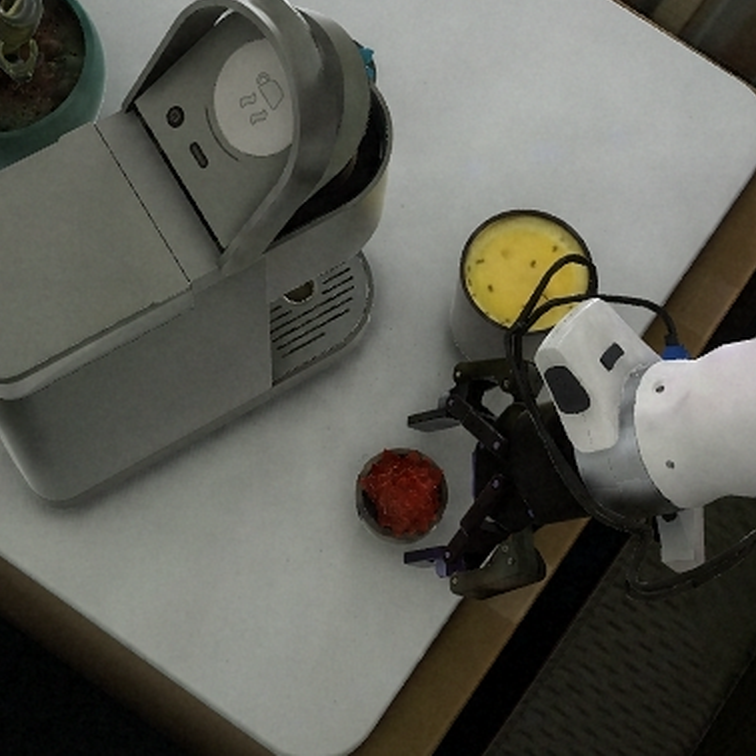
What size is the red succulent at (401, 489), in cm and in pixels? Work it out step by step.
Actual span ≈ 6.4 cm
Edges: (401, 448), (401, 546)
Span in pixels = 546 - 448 = 98 px
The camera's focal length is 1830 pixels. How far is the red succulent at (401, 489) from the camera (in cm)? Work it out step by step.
Distance = focal length × actual span / span in pixels = 1830 × 6.4 / 98 = 119.5 cm
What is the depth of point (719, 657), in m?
1.28
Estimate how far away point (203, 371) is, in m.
1.13
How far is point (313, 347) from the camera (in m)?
1.25
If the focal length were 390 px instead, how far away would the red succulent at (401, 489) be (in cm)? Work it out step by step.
Distance = focal length × actual span / span in pixels = 390 × 6.4 / 98 = 25.5 cm
